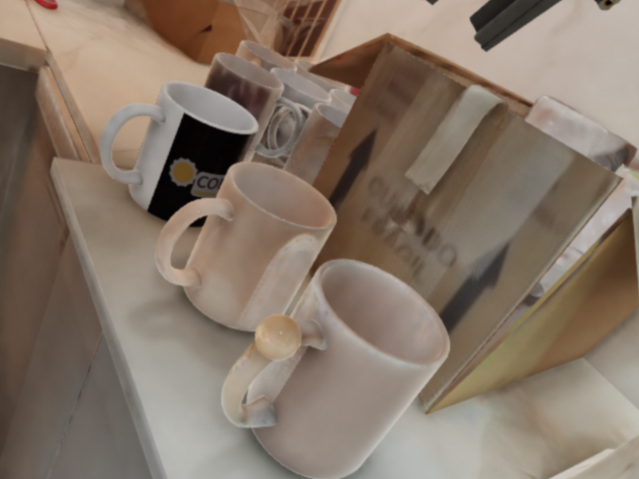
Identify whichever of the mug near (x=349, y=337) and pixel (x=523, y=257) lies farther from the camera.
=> pixel (x=523, y=257)
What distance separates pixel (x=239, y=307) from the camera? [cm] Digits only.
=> 35.5
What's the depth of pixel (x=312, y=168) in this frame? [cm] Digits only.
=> 57.6
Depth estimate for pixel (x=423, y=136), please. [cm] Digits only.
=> 39.1
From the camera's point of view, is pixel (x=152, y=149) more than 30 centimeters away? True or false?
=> True
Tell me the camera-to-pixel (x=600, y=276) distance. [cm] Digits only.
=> 36.4
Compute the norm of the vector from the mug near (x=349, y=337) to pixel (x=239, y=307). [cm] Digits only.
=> 12.3
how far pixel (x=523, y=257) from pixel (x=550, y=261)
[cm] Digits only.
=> 1.7
